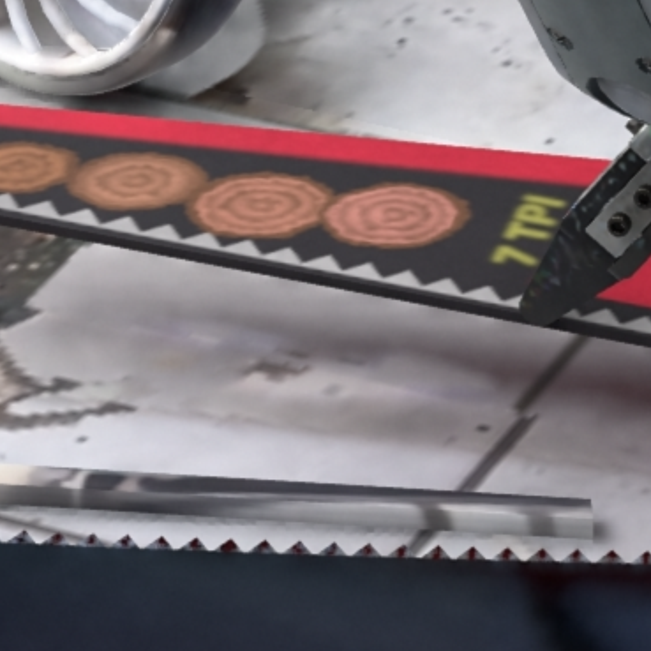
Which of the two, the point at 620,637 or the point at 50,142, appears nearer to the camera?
the point at 620,637

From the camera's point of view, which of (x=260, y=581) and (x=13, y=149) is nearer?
(x=260, y=581)

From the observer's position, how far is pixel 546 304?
1.204 m

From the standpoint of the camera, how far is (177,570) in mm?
1185

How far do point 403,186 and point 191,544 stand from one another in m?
0.118

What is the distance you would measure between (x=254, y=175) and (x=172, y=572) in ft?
0.411

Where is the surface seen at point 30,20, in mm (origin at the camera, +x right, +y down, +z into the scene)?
(-78, -81, 1410)

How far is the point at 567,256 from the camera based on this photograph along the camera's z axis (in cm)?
119.2

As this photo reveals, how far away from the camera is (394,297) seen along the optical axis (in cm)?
122.1

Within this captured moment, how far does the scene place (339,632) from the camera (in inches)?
45.67

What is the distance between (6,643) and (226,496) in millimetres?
80

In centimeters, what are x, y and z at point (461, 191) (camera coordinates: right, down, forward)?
(3.2, -3.2, 126.2)

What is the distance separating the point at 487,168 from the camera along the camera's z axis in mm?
1272

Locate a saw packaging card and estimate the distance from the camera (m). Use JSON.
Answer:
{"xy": [249, 207], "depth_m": 1.254}

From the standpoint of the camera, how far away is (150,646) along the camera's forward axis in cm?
115.7

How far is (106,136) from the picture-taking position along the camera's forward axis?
50.60 inches

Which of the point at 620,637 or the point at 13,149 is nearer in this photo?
the point at 620,637
